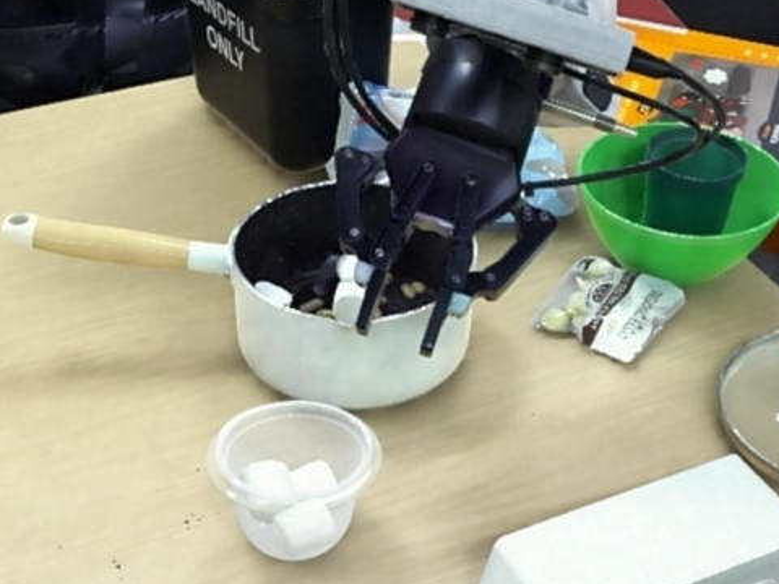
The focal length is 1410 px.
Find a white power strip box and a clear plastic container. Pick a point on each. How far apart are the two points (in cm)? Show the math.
White power strip box: at (714, 549), depth ≈ 77.4 cm
Clear plastic container: at (328, 432), depth ≈ 84.9 cm
Gap in the image plane ≈ 22.6 cm
Depth gap = 84.9 - 77.4 = 7.5 cm
Distance = √(gap in the image plane² + depth gap²) = √(22.6² + 7.5²) = 23.8 cm
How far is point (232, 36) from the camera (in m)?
1.102
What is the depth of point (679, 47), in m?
1.641
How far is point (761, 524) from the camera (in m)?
0.790
